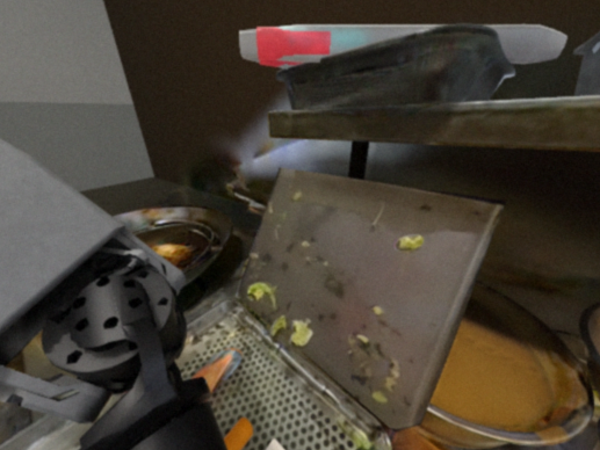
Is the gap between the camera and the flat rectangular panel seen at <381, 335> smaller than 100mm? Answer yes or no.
No
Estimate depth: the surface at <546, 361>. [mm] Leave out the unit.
327
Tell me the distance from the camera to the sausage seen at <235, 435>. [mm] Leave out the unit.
227
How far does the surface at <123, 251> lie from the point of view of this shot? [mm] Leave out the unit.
132
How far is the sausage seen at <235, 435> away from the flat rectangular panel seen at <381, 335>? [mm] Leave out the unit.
196
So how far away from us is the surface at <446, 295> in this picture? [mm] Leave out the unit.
231
